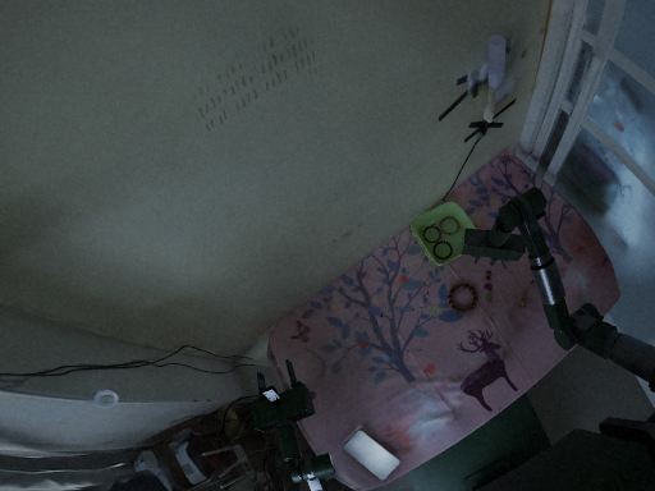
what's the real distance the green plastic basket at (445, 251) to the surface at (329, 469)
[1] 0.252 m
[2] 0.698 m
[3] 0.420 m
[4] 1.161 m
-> [2]
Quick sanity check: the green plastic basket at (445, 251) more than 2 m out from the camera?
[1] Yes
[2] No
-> [2]
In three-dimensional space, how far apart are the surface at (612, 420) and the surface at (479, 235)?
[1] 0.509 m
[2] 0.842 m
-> [1]
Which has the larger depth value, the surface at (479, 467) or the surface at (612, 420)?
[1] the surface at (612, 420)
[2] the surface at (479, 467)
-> [2]
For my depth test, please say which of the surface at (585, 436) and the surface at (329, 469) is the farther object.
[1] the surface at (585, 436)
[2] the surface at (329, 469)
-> [2]
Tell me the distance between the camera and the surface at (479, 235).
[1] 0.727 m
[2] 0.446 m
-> [1]
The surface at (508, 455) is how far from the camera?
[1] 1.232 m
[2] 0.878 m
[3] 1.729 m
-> [2]
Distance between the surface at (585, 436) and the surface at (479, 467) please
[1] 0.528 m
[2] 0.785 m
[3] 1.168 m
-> [2]
